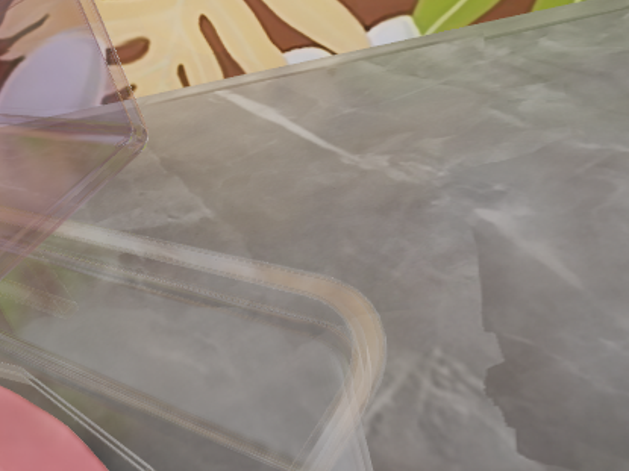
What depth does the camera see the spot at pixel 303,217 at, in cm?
Depth: 22.8 centimetres.

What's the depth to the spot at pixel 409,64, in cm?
The camera is 28.2 centimetres from the spot at pixel 409,64.

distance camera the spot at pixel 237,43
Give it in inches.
Estimated at 13.8 inches.

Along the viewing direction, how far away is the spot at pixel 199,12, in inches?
The camera is 13.5 inches from the spot at pixel 199,12.

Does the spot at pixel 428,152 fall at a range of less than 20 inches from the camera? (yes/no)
yes

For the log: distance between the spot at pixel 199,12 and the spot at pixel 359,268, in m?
That's roughly 0.203 metres.

